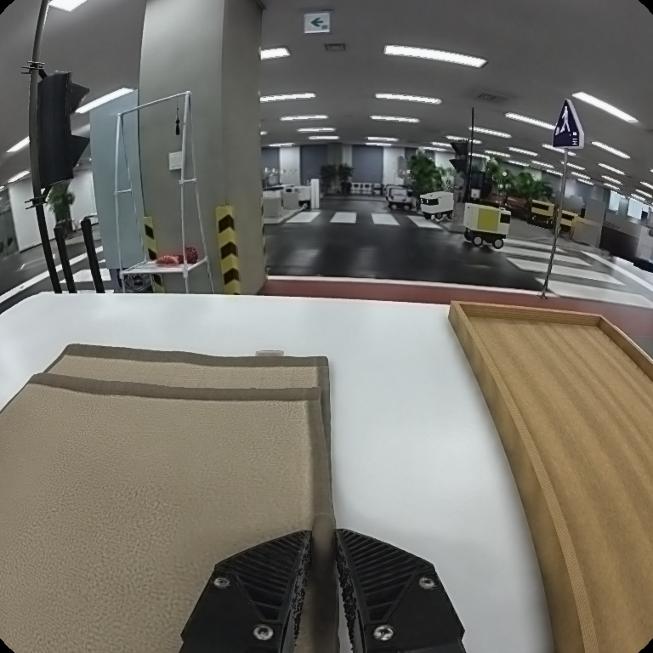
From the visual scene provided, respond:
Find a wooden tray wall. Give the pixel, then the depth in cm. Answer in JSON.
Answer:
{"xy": [514, 429], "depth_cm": 18.1}

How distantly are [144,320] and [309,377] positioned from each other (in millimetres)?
264

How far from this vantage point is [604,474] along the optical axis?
143 mm

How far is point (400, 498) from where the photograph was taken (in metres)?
0.17

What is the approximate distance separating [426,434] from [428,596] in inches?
6.17

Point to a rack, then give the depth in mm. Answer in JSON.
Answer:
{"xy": [183, 267], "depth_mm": 1784}

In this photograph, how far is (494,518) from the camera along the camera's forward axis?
144 mm

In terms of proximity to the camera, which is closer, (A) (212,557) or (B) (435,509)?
(A) (212,557)

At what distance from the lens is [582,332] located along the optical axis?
32.7 cm

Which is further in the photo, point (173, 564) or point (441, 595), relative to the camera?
point (173, 564)

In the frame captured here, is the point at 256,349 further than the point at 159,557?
Yes

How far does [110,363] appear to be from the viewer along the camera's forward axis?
0.904 feet

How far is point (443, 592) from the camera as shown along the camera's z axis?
0.203 feet

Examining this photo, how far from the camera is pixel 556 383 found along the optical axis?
0.24 metres

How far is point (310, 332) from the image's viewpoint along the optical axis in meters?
0.35

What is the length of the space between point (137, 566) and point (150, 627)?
1.37 inches

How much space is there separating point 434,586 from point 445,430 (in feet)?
0.52

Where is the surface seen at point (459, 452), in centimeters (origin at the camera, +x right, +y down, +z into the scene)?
(9.4, 8.9, 19.4)

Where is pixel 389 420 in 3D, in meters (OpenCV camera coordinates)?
(0.048, 0.072, 0.227)
